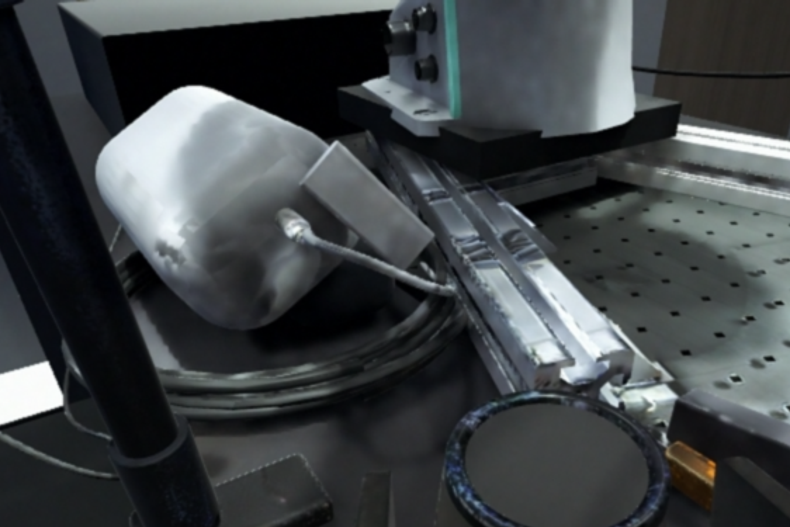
Give me the width of the white rounded box at column 200, row 166, please.
a) 9.5 cm
b) 18.2 cm
Answer:
a)
Can u tell how long the white rounded box at column 200, row 166 is
a) 8.0 cm
b) 4.0 cm
c) 16.1 cm
d) 32.4 cm
Answer:
c)
What's the distance to the white rounded box at column 200, row 166 from the camera position?
a) 26.6 cm
b) 12.5 cm
c) 56.5 cm
d) 120.1 cm
Answer:
a)
